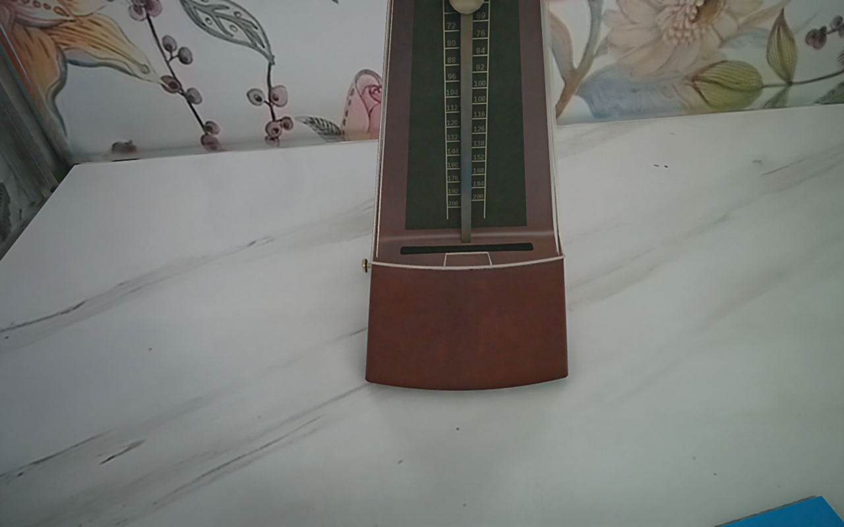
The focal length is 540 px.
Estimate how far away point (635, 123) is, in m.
0.431
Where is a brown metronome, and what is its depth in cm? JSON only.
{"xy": [507, 328], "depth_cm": 22.2}
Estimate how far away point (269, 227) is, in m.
0.346
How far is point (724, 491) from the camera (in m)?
0.205
